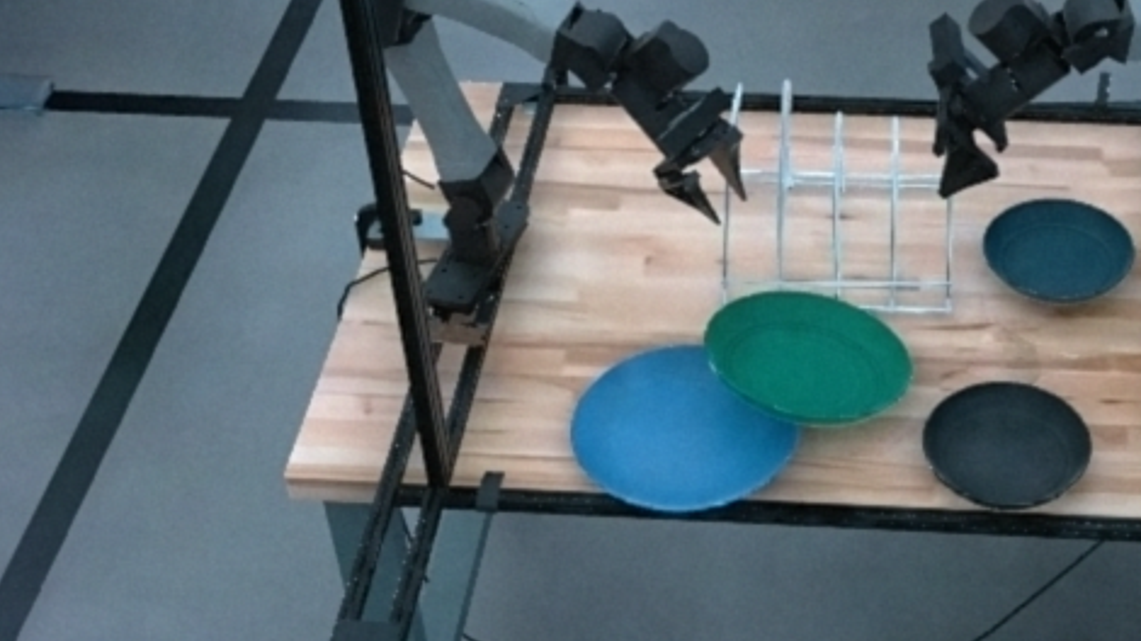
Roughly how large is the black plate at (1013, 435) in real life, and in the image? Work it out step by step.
True size ≈ 19.4 cm
Edge pixels: (922, 445), (1091, 445)
Size in pixels = 1091 - 922 = 169 px
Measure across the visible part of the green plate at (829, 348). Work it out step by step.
True size ≈ 24.3 cm
Edge pixels: (708, 359), (910, 359)
Size in pixels = 910 - 708 = 202 px
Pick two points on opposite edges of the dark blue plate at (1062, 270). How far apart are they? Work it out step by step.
True size ≈ 19.3 cm
Edge pixels: (983, 252), (1135, 252)
Size in pixels = 1135 - 983 = 152 px
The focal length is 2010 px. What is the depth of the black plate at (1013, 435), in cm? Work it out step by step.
Distance from the camera = focal length × true size / size in pixels = 2010 × 19.4 / 169 = 230.7 cm
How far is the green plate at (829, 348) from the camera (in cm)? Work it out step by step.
Distance from the camera = focal length × true size / size in pixels = 2010 × 24.3 / 202 = 241.8 cm
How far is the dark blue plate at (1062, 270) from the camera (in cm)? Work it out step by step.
Distance from the camera = focal length × true size / size in pixels = 2010 × 19.3 / 152 = 255.2 cm
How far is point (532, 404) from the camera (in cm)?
238.2
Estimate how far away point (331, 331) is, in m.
3.629
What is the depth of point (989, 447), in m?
2.327
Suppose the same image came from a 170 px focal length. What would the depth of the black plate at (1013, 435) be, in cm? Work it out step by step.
Distance from the camera = focal length × true size / size in pixels = 170 × 19.4 / 169 = 19.5 cm
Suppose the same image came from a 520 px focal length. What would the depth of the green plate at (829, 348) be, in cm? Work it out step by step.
Distance from the camera = focal length × true size / size in pixels = 520 × 24.3 / 202 = 62.6 cm
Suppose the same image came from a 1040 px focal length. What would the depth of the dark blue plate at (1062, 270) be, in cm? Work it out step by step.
Distance from the camera = focal length × true size / size in pixels = 1040 × 19.3 / 152 = 132.1 cm
